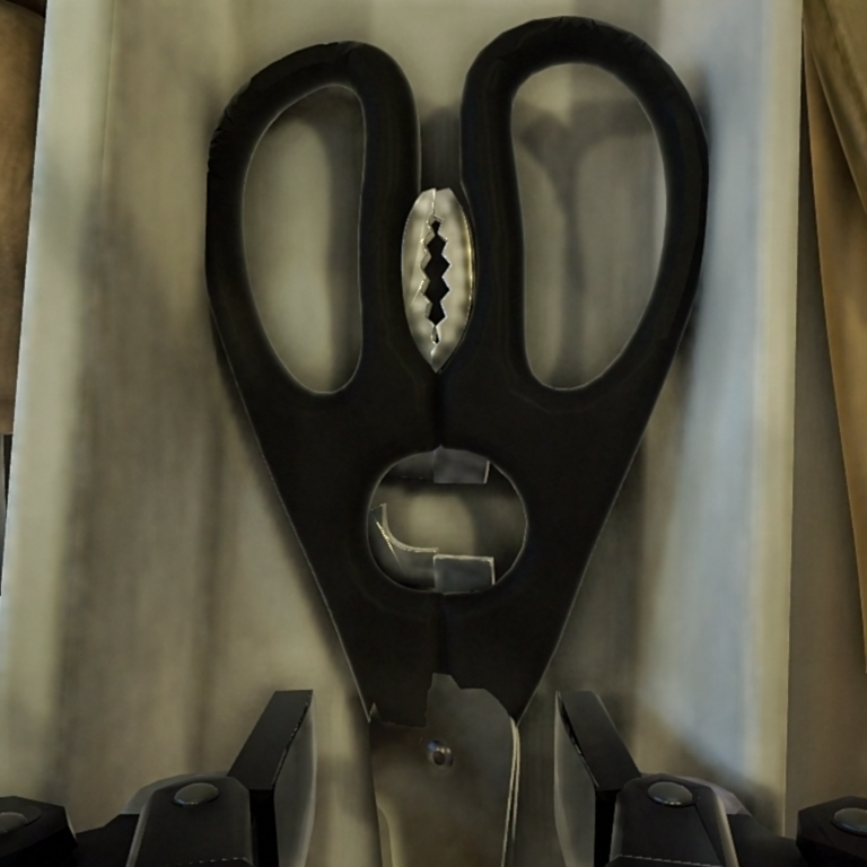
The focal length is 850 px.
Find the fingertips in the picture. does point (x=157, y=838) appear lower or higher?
lower

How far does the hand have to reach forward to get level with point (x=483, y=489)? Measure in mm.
15 mm

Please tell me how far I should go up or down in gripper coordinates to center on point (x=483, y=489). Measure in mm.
up by 41 mm

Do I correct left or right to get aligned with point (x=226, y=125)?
left

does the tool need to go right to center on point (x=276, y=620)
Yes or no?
no

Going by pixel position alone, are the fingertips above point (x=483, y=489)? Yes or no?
no

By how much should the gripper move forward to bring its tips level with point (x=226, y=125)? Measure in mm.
8 mm

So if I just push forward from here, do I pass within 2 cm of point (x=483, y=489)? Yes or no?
no

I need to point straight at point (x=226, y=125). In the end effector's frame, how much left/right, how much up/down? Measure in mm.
left by 36 mm, up by 104 mm

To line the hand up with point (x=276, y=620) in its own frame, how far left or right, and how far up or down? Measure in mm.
left by 28 mm, up by 17 mm

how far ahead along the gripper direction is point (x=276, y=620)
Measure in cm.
1.3 cm

